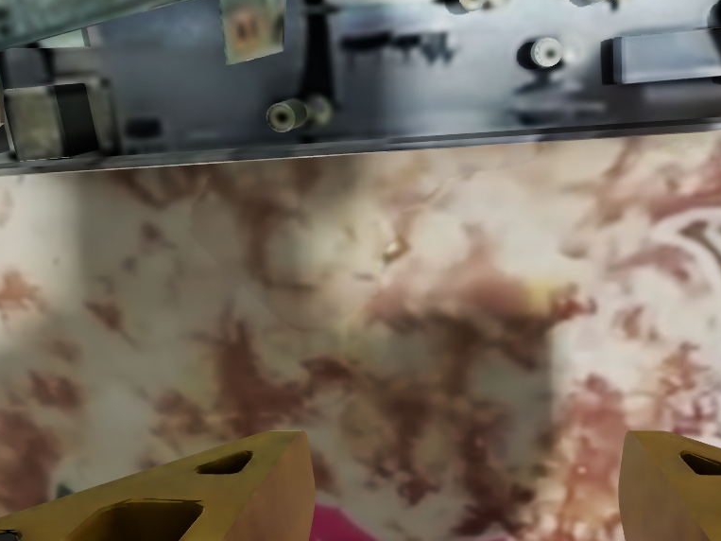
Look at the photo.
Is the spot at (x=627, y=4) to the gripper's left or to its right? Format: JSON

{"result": "right"}

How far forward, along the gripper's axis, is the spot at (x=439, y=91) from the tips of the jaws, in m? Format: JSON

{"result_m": 0.046}

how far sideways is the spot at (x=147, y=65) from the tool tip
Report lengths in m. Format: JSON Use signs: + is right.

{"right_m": -0.056}

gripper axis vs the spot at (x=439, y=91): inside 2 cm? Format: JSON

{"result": false}

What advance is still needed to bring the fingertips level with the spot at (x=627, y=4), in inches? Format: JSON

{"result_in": 1.9}

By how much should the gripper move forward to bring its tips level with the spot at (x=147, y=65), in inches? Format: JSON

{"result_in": 1.9}

